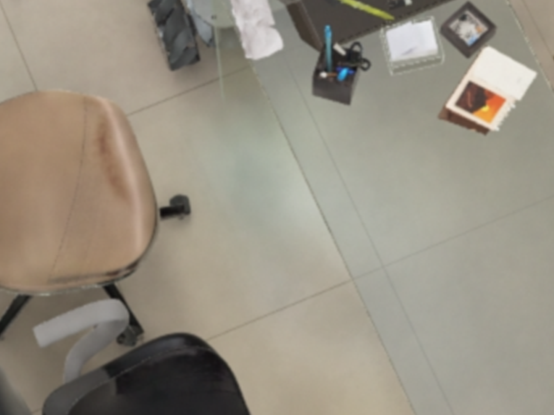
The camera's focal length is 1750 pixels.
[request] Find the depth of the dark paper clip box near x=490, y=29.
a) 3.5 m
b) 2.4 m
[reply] a
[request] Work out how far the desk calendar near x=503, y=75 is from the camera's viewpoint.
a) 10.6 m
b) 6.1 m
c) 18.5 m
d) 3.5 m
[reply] d
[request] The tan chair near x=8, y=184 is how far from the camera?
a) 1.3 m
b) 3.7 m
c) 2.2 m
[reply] b
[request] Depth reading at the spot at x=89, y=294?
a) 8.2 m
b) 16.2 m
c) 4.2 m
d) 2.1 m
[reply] c
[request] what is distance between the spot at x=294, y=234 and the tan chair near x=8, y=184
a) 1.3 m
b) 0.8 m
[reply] b
